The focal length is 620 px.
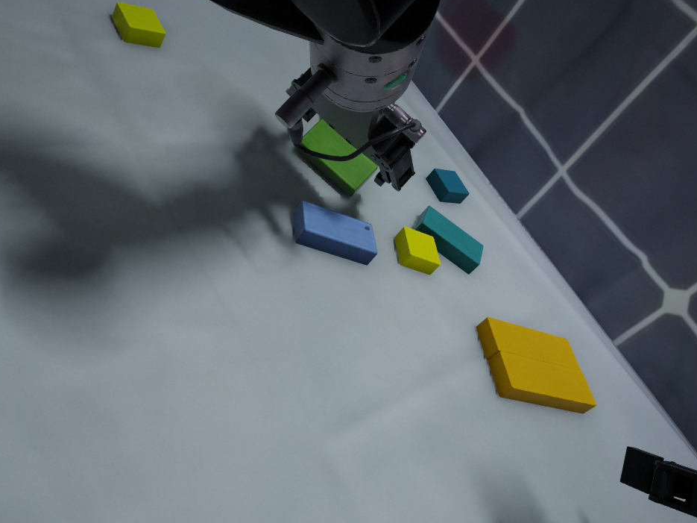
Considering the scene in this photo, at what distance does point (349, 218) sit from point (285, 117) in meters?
0.17

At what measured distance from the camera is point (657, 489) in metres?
0.29

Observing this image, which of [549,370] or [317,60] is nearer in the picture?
[317,60]

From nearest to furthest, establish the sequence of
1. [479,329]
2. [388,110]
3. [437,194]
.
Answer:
[388,110]
[479,329]
[437,194]

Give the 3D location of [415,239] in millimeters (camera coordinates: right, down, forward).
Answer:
(53, -18, 485)

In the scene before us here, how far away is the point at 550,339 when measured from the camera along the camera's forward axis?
0.50m

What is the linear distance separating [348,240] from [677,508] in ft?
0.82

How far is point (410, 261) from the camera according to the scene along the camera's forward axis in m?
0.47

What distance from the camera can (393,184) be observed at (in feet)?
1.48

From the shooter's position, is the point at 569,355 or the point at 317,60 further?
the point at 569,355

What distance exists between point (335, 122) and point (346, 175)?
7.5 centimetres

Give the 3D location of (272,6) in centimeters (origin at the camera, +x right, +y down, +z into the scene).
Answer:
(-3.2, -10.9, 26.4)

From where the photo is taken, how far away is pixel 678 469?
28.3 cm

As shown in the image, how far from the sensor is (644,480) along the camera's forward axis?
0.31 m

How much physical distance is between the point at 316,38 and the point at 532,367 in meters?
0.30

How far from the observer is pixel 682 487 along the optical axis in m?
0.29

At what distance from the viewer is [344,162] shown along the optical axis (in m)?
0.49
